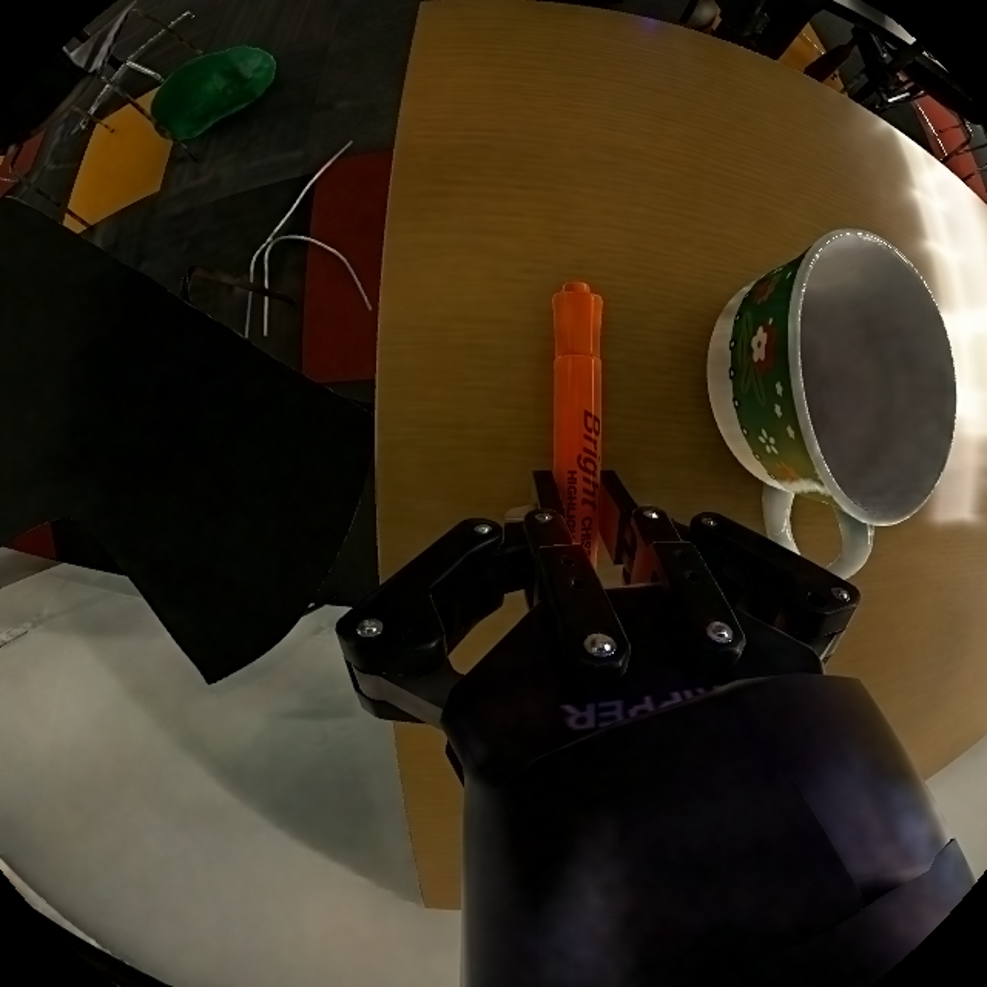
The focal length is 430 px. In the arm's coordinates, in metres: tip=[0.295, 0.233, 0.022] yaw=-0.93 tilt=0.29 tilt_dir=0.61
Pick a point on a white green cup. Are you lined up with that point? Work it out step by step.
White green cup: at (862, 358)
Where the gripper would land: (558, 482)
Error right in the picture ≈ 0.170 m
Error up in the picture ≈ 0.070 m
Picture right, in the arm's axes = (cos(yaw), sin(yaw)) = (cos(-0.93), sin(-0.93)) = (0.598, -0.802)
Picture up, in the arm's axes = (-sin(yaw), cos(yaw)) = (0.802, 0.598)
Move = error right × picture right + error up × picture up = 0.170 × (0.598, -0.802) + 0.070 × (0.802, 0.598) = (0.158, -0.094) m
Goal = tip + move = (0.295, 0.233) + (0.158, -0.094) = (0.453, 0.139) m
Distance to move = √(0.158² + (-0.094)²) = 0.184 m
Lined up (within 0.02 m)? 0.184 ≥ 0.02, so no
